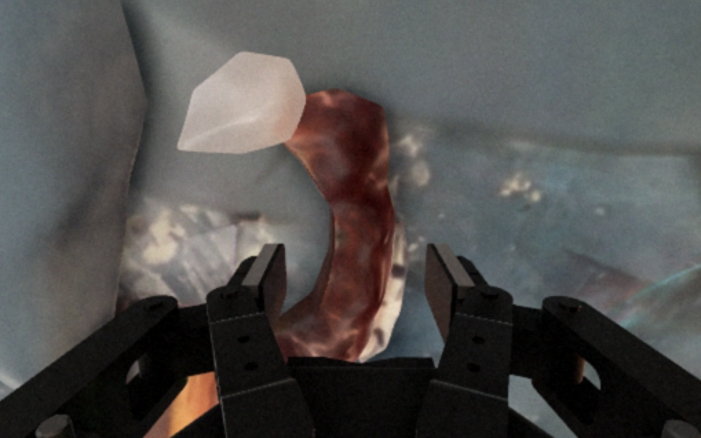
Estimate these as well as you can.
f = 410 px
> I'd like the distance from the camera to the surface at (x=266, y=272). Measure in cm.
12.7 cm
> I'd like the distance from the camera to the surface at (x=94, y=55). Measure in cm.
16.1 cm
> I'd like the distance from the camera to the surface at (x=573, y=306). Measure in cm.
10.2 cm
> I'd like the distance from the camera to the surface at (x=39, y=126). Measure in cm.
15.0 cm
